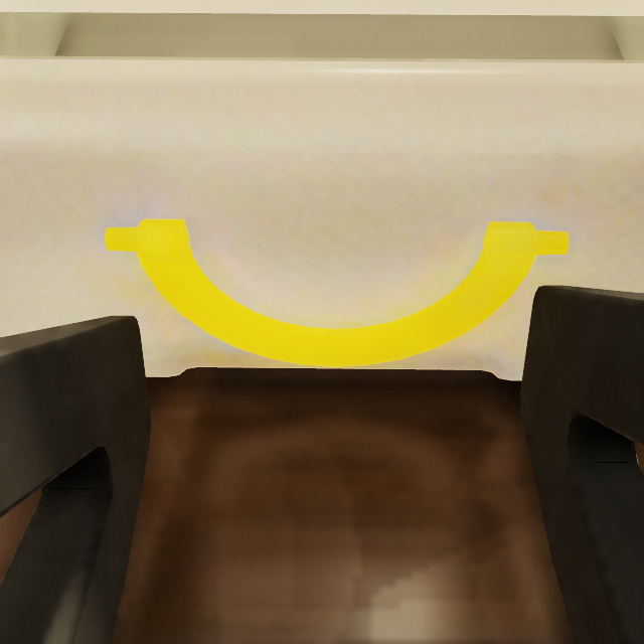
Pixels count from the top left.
Which one is more distant from the lens: the spot at pixel column 500, row 262 or the spot at pixel column 365, row 470?
The spot at pixel column 365, row 470.
Which is nearer to us in this shot, the spot at pixel column 303, row 397 or the spot at pixel column 548, row 503?
The spot at pixel column 548, row 503.
Estimate the true distance between the spot at pixel column 255, row 495 and the spot at pixel column 365, row 470. Give it in millimetres. Say it as you would aloud.
Fourteen millimetres.
Which is at less depth: the spot at pixel column 107, row 171 or the spot at pixel column 255, row 495?
The spot at pixel column 107, row 171.
how far is the spot at pixel column 500, row 262 from the spot at pixel column 303, row 397 in real life
Give it in millimetres. Say it as you would aloud.
Thirty-seven millimetres.
So how far away from us is the spot at pixel column 108, row 313 in this picture? Give it in millimetres. Say it as you would aloud.
Eighty-two millimetres.
Estimate, in the real 3D scene, the distance from the spot at pixel column 108, row 313 to the spot at pixel column 107, row 171. Give it in millimetres. Say it as you would aloud.
Twenty-one millimetres.
